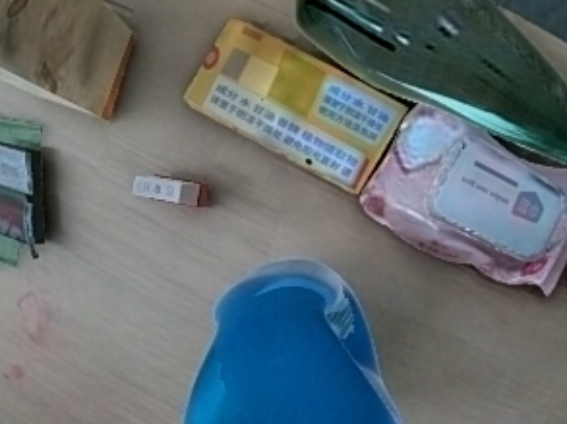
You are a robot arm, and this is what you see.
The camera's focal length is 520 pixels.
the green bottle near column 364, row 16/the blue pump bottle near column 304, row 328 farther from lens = The green bottle.
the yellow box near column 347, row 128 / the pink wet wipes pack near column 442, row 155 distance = 70 millimeters.
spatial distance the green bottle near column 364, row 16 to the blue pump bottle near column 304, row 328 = 209 millimeters.
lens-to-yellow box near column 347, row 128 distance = 361 millimeters.
